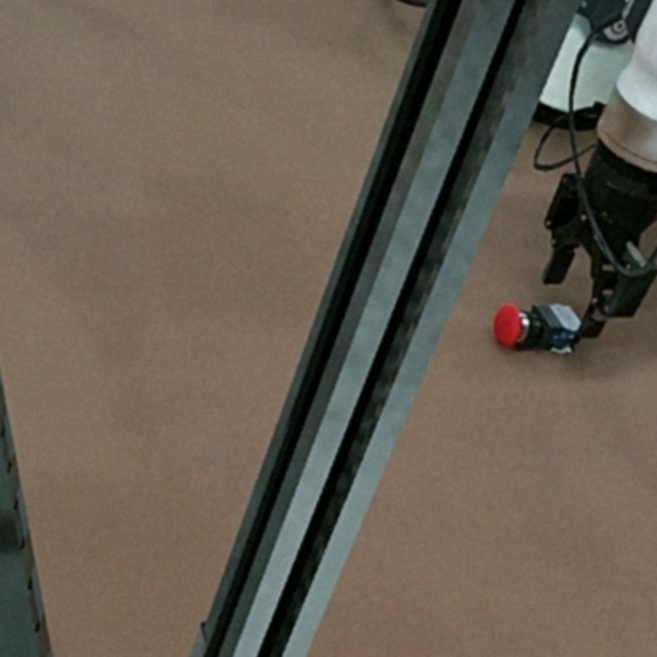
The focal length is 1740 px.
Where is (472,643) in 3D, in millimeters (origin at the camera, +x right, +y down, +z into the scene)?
(107, 234, 1287)

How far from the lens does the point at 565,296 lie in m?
1.683

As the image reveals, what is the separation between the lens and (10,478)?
1330mm

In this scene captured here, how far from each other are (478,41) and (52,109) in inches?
43.05

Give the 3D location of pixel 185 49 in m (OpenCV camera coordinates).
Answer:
(-0.149, -0.291, 1.839)

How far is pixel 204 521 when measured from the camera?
1.307 meters

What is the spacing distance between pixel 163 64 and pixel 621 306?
57.2 centimetres

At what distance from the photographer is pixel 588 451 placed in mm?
1506

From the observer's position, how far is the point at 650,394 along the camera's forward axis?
159.7 centimetres

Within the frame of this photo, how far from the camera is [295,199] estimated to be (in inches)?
66.10

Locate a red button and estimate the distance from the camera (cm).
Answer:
(516,328), 156.5 cm

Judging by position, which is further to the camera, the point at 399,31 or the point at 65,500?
the point at 399,31

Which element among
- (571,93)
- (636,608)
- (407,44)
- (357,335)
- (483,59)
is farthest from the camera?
(407,44)

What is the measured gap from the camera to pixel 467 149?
68.2 centimetres

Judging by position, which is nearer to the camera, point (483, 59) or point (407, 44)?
point (483, 59)

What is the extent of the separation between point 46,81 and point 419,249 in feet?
3.522

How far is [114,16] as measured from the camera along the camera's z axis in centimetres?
185.0

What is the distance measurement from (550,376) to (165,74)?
521 millimetres
